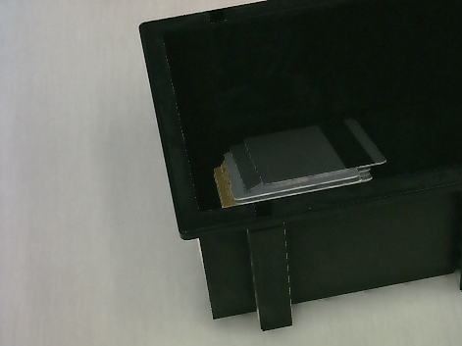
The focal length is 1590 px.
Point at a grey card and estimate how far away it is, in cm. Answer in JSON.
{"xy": [283, 160], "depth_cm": 70.8}
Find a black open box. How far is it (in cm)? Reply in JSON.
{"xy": [451, 171], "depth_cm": 64.2}
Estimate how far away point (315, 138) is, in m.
0.736
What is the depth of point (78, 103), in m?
0.781
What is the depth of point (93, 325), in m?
0.698
